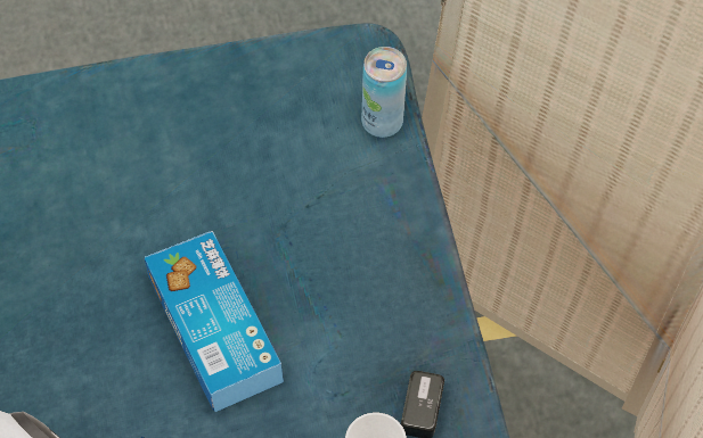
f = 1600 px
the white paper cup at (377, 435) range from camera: 6.4 feet
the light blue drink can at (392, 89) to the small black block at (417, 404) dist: 1.4 feet
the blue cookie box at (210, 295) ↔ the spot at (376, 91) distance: 1.1 feet
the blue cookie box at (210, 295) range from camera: 6.7 feet
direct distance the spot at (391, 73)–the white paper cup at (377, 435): 1.6 feet
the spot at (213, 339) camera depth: 6.6 feet
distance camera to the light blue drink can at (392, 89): 6.9 feet
